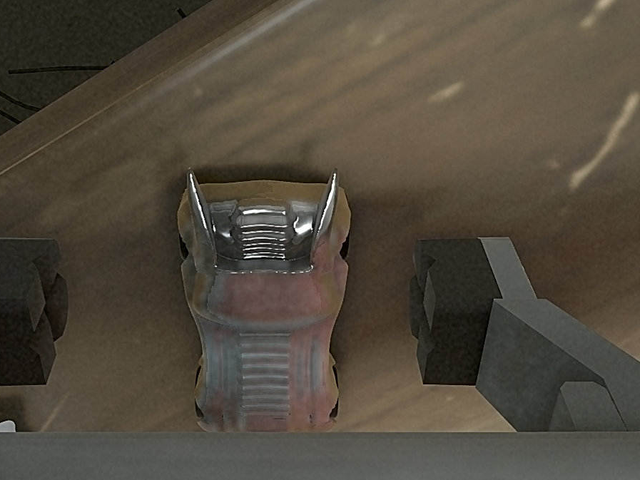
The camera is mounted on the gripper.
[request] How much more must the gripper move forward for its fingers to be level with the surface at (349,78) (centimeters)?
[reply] Approx. 1.8 centimeters.
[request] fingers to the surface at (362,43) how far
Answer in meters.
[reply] Approx. 0.042 meters.
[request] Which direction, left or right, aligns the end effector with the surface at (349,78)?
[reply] Right.
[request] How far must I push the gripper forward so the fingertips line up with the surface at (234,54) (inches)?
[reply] Approx. 0.7 inches.
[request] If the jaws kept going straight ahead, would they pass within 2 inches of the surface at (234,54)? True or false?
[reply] True.
